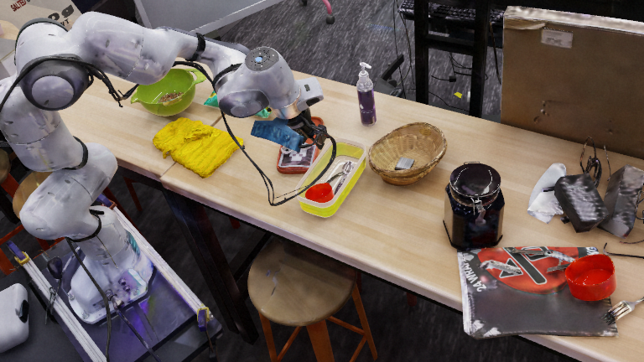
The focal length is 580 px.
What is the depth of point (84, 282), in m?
1.426
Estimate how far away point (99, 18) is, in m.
1.053
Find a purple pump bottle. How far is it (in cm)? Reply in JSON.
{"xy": [369, 114], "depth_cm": 167.3}
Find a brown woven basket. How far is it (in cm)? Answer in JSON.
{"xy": [392, 145], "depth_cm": 157.4}
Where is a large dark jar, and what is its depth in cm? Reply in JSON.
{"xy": [464, 191], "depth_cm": 124.7}
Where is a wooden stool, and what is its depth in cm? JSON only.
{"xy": [277, 289], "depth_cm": 173.7}
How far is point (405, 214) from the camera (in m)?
1.457
